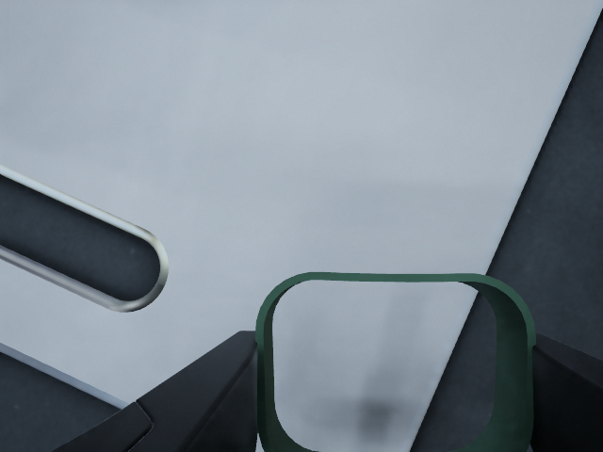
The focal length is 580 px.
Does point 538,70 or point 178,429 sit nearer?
point 178,429

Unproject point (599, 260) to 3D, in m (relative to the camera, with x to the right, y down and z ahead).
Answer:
(0.092, 0.011, 0.179)

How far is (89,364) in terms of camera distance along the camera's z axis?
0.175 meters

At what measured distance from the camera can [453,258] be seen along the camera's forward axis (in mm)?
174

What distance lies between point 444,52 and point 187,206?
0.092m

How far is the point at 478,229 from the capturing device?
174 millimetres

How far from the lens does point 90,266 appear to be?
0.184 m

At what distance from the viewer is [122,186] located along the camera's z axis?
0.585ft

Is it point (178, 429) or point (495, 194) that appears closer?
point (178, 429)

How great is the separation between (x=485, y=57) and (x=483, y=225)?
0.169 feet

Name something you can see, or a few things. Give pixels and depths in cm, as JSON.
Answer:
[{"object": "dark green ring", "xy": [513, 411], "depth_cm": 10.2}]

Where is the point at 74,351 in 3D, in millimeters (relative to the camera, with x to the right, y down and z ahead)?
(-68, 38, 175)

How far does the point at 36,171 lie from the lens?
180mm

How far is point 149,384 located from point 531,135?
0.138 meters

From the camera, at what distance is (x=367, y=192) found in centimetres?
17.6

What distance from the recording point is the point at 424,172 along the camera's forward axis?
0.577 ft
